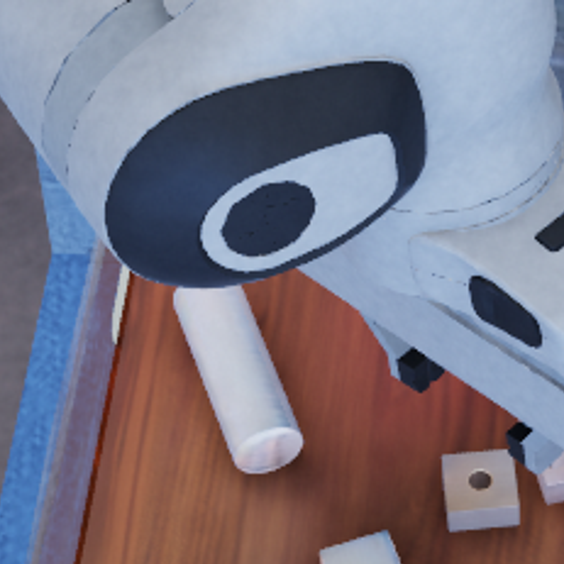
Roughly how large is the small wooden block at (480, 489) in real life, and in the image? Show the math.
Actual size: about 3.2 cm
Endpoints: (477, 451), (484, 527)
Size in the image = sqrt((484 - 477)^2 + (527 - 451)^2) = 76 px
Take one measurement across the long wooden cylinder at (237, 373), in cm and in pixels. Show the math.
Actual size: about 2.9 cm
Endpoints: (205, 387), (270, 361)
Size in the image = sqrt((270 - 205)^2 + (387 - 361)^2) = 70 px
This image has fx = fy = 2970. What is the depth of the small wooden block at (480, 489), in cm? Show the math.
Distance = focal length * actual size / size in the image = 2970 * 3.2 / 76 = 125.1 cm
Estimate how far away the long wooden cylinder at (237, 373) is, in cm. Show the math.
Distance = focal length * actual size / size in the image = 2970 * 2.9 / 70 = 123.0 cm
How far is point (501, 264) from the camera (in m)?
1.025
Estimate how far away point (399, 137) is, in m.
0.960
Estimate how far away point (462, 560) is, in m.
1.211
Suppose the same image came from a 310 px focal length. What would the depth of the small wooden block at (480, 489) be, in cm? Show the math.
Distance = focal length * actual size / size in the image = 310 * 3.2 / 76 = 13.1 cm
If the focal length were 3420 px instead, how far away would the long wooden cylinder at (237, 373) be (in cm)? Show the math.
Distance = focal length * actual size / size in the image = 3420 * 2.9 / 70 = 141.7 cm
